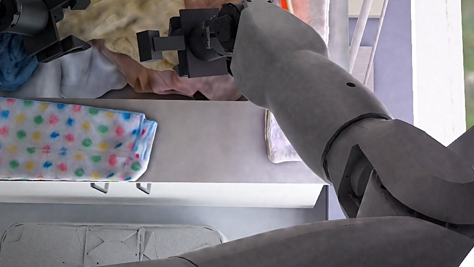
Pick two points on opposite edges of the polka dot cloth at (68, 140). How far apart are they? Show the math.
Actual size ≈ 11.2 cm
Edges: (64, 179), (72, 104)
Size in the image = √((72 - 64)² + (179 - 104)²) = 75 px
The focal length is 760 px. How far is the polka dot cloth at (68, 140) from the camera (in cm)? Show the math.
Distance = focal length · actual size / size in the image = 760 · 11.2 / 75 = 113.5 cm
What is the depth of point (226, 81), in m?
1.27
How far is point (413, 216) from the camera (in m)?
0.64
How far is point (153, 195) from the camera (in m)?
1.70
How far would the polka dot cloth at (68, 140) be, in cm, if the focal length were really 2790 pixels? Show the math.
Distance = focal length · actual size / size in the image = 2790 · 11.2 / 75 = 416.6 cm
